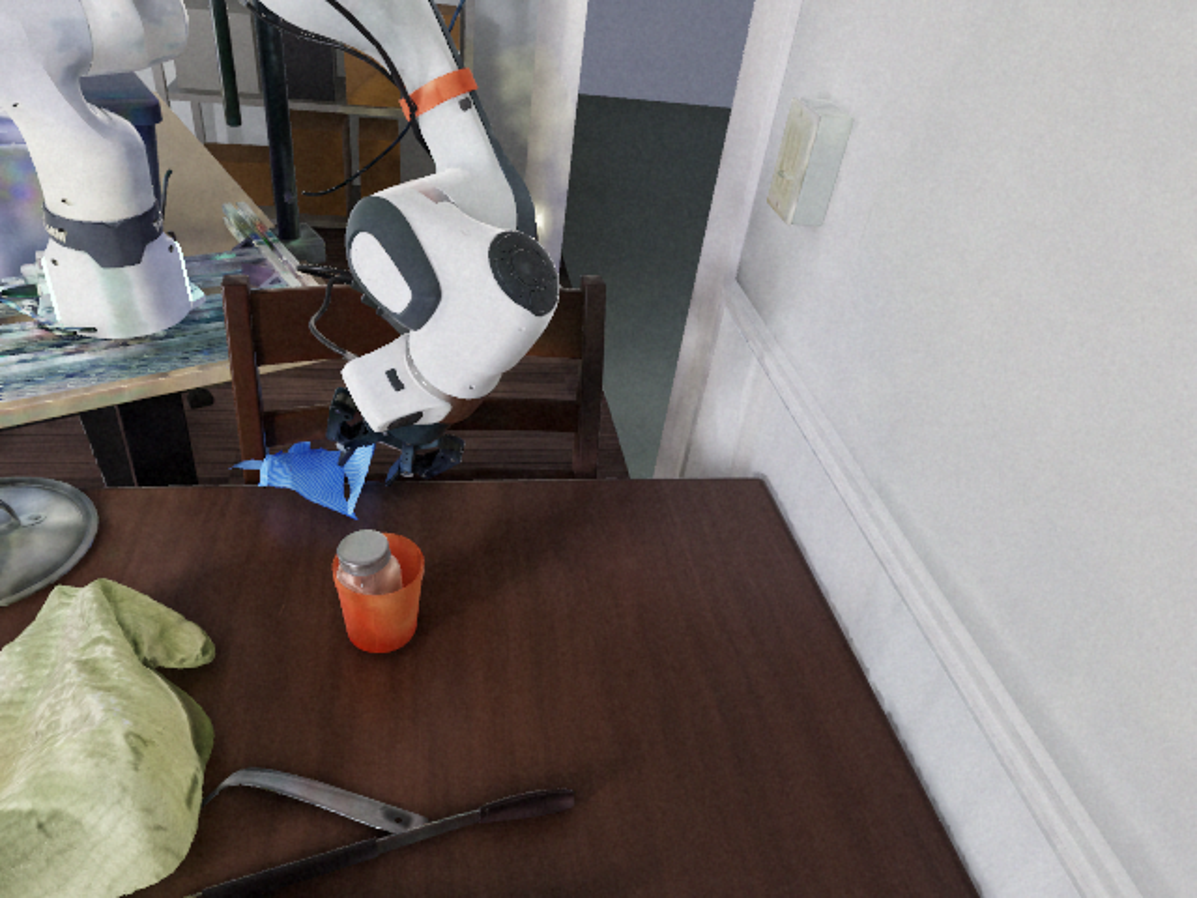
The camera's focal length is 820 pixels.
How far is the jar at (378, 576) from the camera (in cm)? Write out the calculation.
True size: about 4.8 cm
Edges: (342, 583), (400, 573)
Size in pixels = sqrt((400 - 342)^2 + (583 - 573)^2) = 59 px
Distance = focal length * true size / size in pixels = 820 * 4.8 / 59 = 66.7 cm
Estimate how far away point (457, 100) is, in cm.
69.4
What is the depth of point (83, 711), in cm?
57.1
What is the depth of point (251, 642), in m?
0.729
